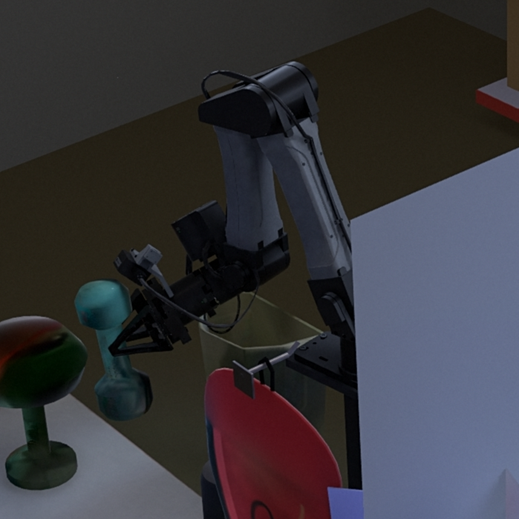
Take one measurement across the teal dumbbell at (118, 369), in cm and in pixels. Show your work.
True span ~ 19.4 cm
Edges: (97, 279), (130, 419)
Apparent span = sqrt((130 - 97)**2 + (419 - 279)**2) = 144 px
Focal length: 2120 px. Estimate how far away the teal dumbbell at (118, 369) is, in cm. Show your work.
Distance = focal length * true span / apparent span = 2120 * 19.4 / 144 = 285.6 cm
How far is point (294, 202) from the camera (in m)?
2.626
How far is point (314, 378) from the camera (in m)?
2.737
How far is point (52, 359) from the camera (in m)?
2.499
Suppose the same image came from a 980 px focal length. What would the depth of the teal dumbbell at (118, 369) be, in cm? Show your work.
Distance = focal length * true span / apparent span = 980 * 19.4 / 144 = 132.0 cm
